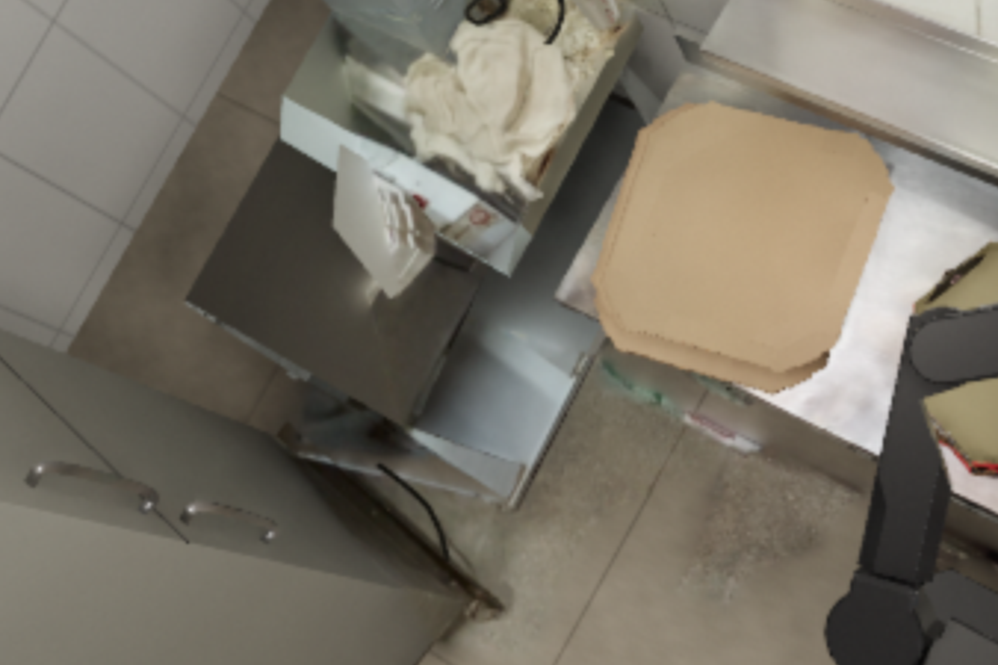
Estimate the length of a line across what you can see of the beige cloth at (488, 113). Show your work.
Real size ≈ 32.2 cm
Endpoints: (463, 165), (530, 29)
Apparent size = sqrt((530 - 463)^2 + (165 - 29)^2) = 152 px
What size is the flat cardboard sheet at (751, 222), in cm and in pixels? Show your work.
Real size ≈ 42.3 cm
Endpoints: (705, 348), (789, 121)
Apparent size = sqrt((789 - 705)^2 + (348 - 121)^2) = 242 px
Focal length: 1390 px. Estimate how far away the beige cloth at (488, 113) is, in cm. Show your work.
Distance = focal length * real size / apparent size = 1390 * 32.2 / 152 = 294.5 cm
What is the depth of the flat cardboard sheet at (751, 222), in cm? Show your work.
Distance = focal length * real size / apparent size = 1390 * 42.3 / 242 = 243.0 cm
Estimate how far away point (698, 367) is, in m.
2.385
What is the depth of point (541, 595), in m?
3.326
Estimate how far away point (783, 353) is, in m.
2.320
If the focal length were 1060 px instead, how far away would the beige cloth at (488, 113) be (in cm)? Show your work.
Distance = focal length * real size / apparent size = 1060 * 32.2 / 152 = 224.6 cm
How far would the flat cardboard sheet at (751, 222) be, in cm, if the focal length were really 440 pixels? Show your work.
Distance = focal length * real size / apparent size = 440 * 42.3 / 242 = 76.9 cm
